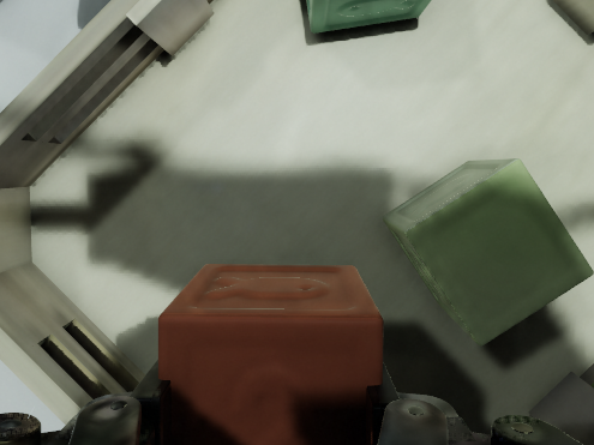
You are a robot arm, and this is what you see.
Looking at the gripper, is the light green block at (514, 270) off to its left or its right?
Right!

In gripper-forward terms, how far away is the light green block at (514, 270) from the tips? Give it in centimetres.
3.6 centimetres forward.

